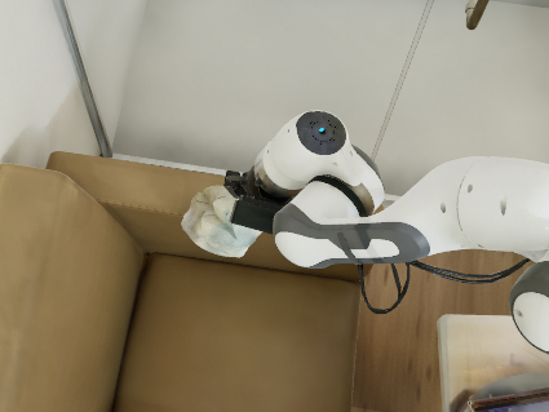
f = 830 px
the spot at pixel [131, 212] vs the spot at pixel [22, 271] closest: spot at pixel [22, 271]
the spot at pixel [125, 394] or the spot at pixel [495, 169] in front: spot at pixel [495, 169]
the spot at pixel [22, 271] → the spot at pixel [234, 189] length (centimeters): 42
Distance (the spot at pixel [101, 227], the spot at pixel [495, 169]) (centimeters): 93
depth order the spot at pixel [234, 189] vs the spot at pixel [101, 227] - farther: spot at pixel [101, 227]
